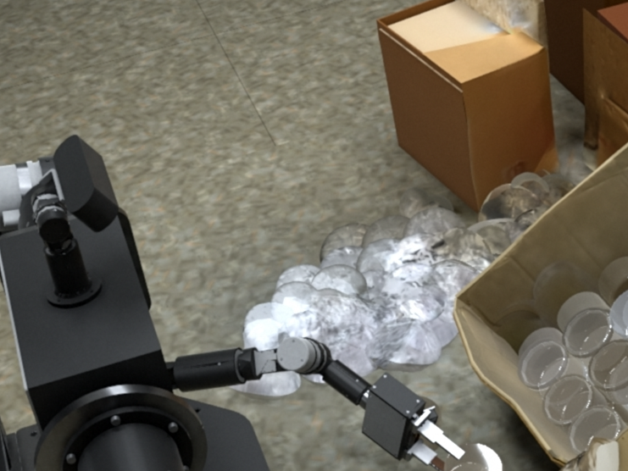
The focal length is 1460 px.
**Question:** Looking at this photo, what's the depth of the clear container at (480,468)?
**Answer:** 2.29 m.

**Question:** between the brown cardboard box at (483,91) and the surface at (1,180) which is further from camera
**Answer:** The brown cardboard box at (483,91).

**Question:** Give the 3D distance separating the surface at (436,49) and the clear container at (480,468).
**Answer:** 1.10 m.

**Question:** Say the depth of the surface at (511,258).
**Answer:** 2.50 m.

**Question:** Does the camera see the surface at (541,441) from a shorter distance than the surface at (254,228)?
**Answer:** Yes.

